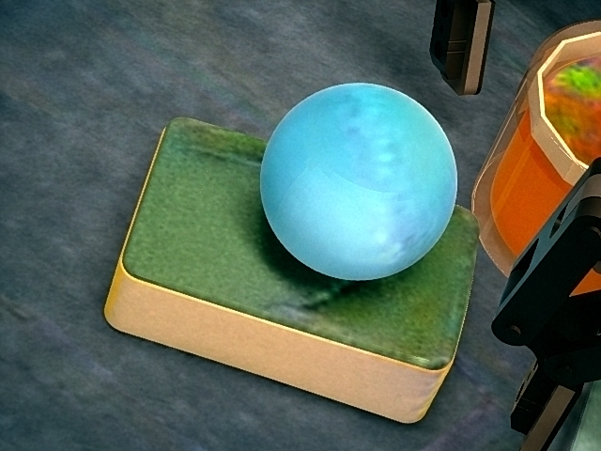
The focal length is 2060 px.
(1) The blue ball seen at 365,208 from the spot at 496,118, distance? Answer in centimetres. Number only.
Solution: 16.2
(2) distance from camera to the spot at 132,131? Answer in centimetres. Number only.
Solution: 71.2
(3) Tell me the distance between the camera and the blue ball seen at 365,208. Answer in centimetres. Number only.
Solution: 61.2
(4) What's the distance to the spot at 369,61 from the camera position? Answer in centimetres. Number only.
Solution: 76.3
(5) Camera distance of the spot at 445,343? Answer in centimetres. Number only.
Solution: 64.6
(6) How far off is the spot at 496,118 from whoever took this picture? Answer in centimetres. Number only.
Solution: 76.1
